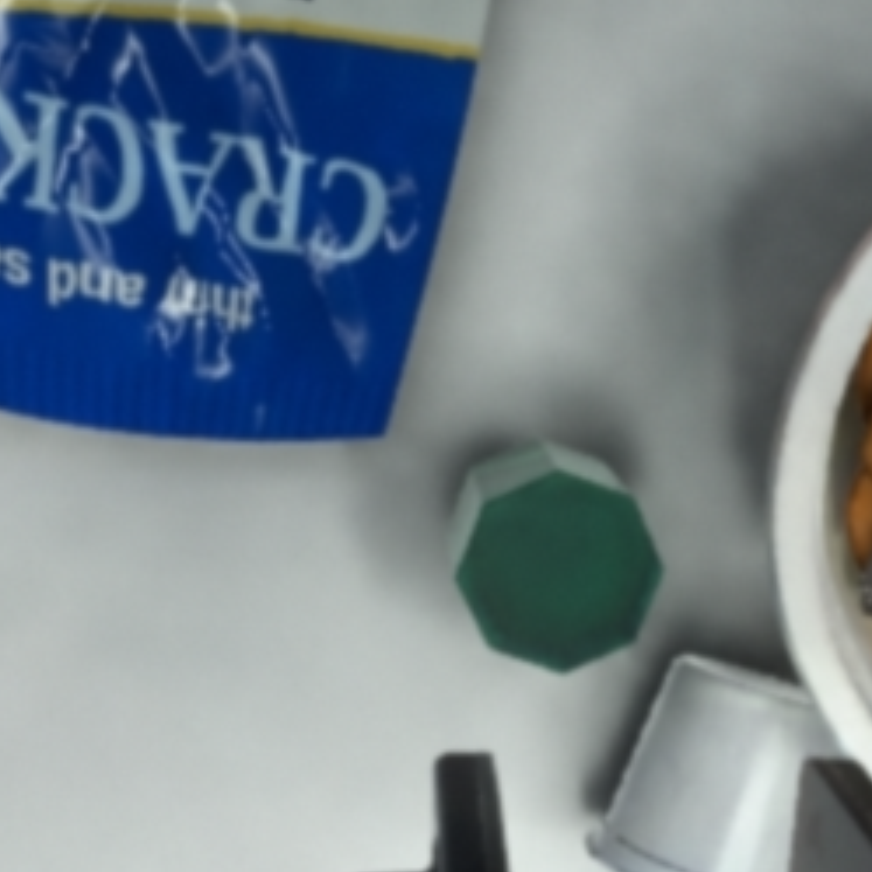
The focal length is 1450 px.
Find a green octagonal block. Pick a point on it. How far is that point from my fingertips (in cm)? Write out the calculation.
Where the fingertips would meet: at (640, 825), depth ≈ 17.1 cm
Green octagonal block: at (562, 541), depth ≈ 27.3 cm
Ahead = object depth − fingertip depth = 27.3 − 17.1 = 10.2 cm
Right of the fingertips ≈ -0.3 cm
Down from the fingertips ≈ -3.6 cm
Straight-line distance = √(ahead² + right² + down²) = √(10.2² + (-0.3)² + (-3.6)²) = 10.8 cm
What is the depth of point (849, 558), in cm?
30.6
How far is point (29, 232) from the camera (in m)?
0.26
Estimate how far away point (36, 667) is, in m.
0.32
